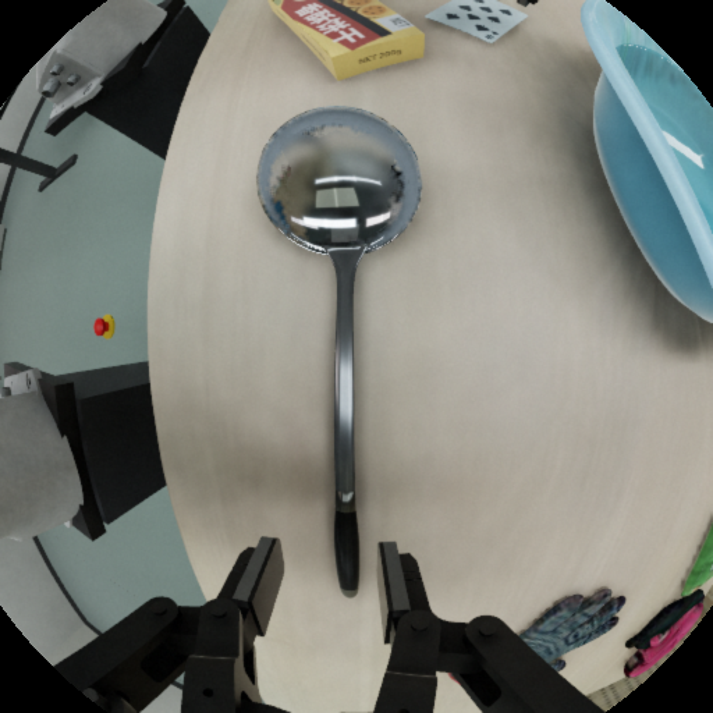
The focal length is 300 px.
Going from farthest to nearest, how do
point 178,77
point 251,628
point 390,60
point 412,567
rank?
point 178,77 → point 390,60 → point 412,567 → point 251,628

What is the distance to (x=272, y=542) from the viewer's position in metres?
0.096

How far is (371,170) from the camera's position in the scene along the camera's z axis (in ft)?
0.397

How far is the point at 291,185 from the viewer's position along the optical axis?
12.6cm

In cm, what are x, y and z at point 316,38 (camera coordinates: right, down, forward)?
(-2.5, -20.0, 11.0)

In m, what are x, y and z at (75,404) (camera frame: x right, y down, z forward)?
(-0.264, 0.045, 0.191)

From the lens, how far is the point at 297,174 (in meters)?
0.122

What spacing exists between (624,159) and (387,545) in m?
0.211

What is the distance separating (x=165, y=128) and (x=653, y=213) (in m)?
0.542

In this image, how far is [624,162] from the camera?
84 millimetres

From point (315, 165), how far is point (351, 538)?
7.54 inches

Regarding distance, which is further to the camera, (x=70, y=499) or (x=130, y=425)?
(x=130, y=425)

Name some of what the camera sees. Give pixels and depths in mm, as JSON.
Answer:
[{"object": "grey knitted glove", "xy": [549, 627], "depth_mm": 135}, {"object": "silver ladle", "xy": [368, 198], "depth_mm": 132}]

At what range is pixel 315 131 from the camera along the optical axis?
10.3 cm

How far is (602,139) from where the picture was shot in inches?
3.76

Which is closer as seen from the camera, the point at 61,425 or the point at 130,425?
the point at 61,425

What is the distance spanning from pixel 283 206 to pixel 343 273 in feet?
0.148

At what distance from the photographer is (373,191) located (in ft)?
0.422
